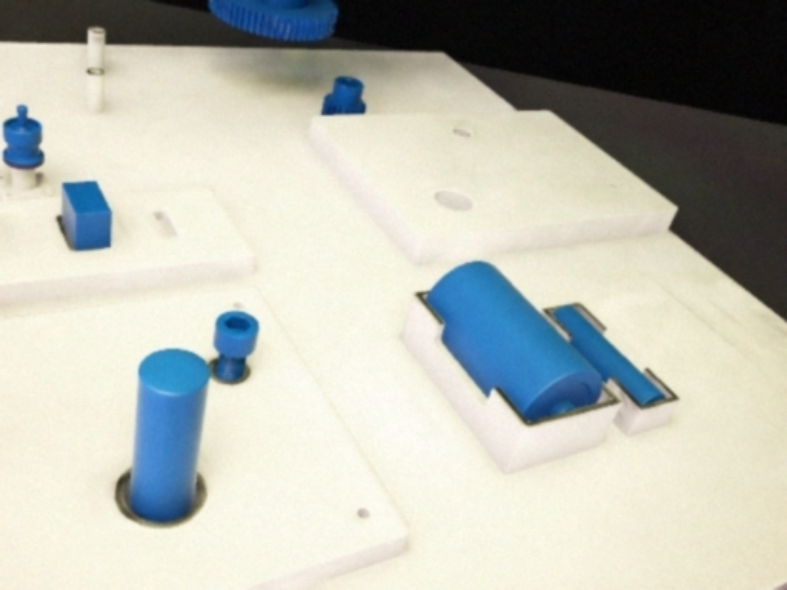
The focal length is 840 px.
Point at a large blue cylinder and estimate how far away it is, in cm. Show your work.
Position in the image: (526, 344)
Edges: (439, 278), (568, 411)
Size in pixels = √((568 - 439)² + (411 - 278)²) = 185 px
Real size ≈ 6.2 cm
Distance from the camera = focal length × real size / size in pixels = 840 × 6.2 / 185 = 28.2 cm
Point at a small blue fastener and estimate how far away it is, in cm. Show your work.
Position in the image: (239, 332)
Edges: (228, 380), (240, 310)
Size in pixels = √((240 - 228)² + (380 - 310)²) = 71 px
Real size ≈ 2.1 cm
Distance from the camera = focal length × real size / size in pixels = 840 × 2.1 / 71 = 24.8 cm
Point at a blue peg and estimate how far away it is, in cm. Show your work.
Position in the image: (169, 452)
Edges: (134, 432), (200, 438)
Size in pixels = √((200 - 134)² + (438 - 432)²) = 66 px
Real size ≈ 1.5 cm
Distance from the camera = focal length × real size / size in pixels = 840 × 1.5 / 66 = 19.1 cm
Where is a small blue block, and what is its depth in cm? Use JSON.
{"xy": [82, 197], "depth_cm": 28.2}
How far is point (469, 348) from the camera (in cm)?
26.8
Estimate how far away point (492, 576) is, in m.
0.224
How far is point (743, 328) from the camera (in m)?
0.356
